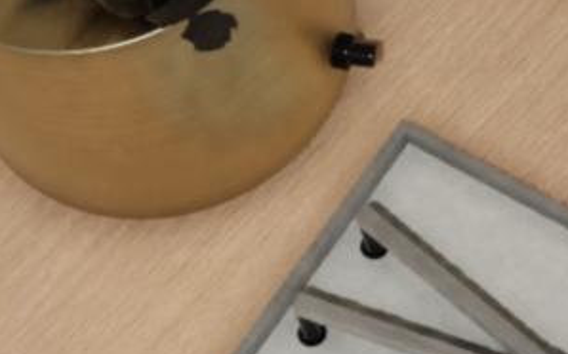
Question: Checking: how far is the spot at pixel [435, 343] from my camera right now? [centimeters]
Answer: 102.5 cm.

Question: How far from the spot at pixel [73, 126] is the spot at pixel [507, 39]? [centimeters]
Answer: approx 13.8 cm

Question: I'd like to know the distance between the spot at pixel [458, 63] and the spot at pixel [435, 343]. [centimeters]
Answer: They're about 10.6 cm apart.

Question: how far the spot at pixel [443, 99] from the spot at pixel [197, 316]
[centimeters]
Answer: They're about 9.5 cm apart.

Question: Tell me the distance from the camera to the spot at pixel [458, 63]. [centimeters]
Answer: It's 109.6 cm away.

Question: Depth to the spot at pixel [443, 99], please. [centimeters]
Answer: I'd say 109.2 cm.

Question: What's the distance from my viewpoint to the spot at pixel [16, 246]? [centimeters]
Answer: About 109.3 cm.

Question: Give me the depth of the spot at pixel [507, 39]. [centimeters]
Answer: Roughly 109.7 cm.

